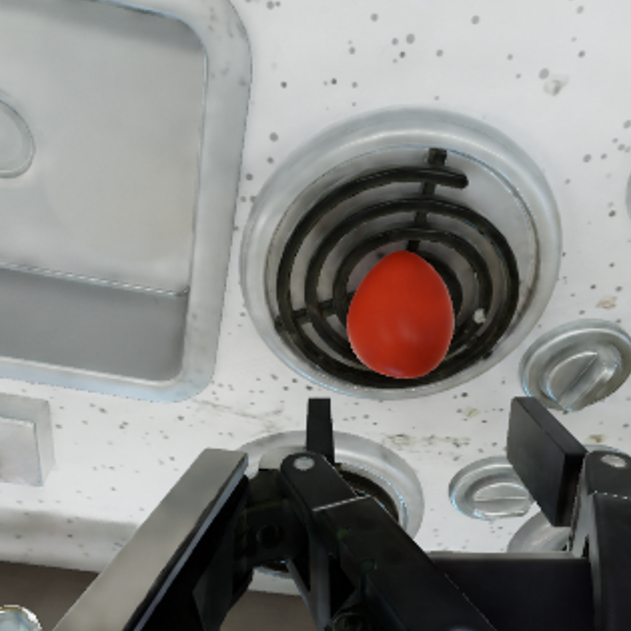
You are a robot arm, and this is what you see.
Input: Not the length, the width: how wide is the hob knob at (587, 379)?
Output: About 3.6 cm across.
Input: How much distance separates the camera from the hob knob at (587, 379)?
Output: Approximately 24.3 cm.
